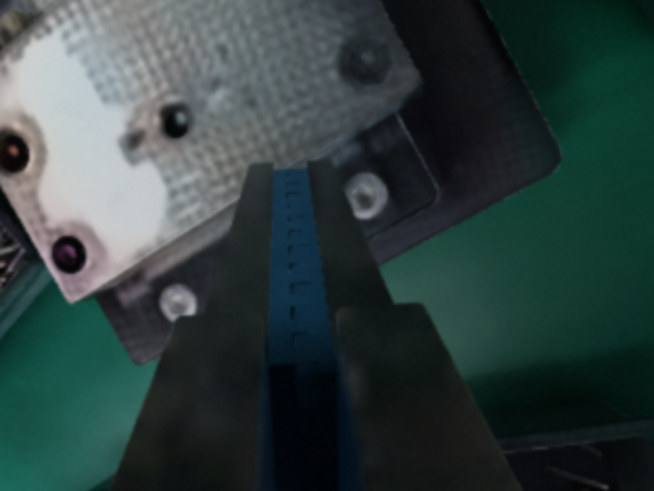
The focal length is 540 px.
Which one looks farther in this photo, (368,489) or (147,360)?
(147,360)

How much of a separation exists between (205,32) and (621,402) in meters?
0.211

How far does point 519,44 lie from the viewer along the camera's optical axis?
0.725 ft

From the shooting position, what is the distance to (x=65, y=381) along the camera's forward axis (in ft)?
0.871

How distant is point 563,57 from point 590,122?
26mm

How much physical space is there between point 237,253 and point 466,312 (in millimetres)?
191

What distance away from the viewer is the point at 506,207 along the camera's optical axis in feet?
0.743

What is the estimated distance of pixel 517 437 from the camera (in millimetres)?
193

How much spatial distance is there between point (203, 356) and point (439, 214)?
0.153 meters

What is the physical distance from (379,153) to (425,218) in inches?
2.34

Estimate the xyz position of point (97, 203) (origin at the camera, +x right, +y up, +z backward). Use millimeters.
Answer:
(-53, 9, -123)

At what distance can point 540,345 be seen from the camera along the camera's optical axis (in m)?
0.229

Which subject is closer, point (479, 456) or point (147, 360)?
point (479, 456)

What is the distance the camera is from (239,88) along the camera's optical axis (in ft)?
0.381

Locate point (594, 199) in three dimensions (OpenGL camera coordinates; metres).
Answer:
(0.102, 0.017, -0.221)

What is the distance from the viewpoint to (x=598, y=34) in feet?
0.711

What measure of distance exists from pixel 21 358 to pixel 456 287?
220mm

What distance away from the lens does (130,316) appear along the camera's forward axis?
5.35 inches

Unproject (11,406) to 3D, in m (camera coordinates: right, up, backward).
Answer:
(-0.169, -0.086, -0.272)

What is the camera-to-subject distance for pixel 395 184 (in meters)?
0.123
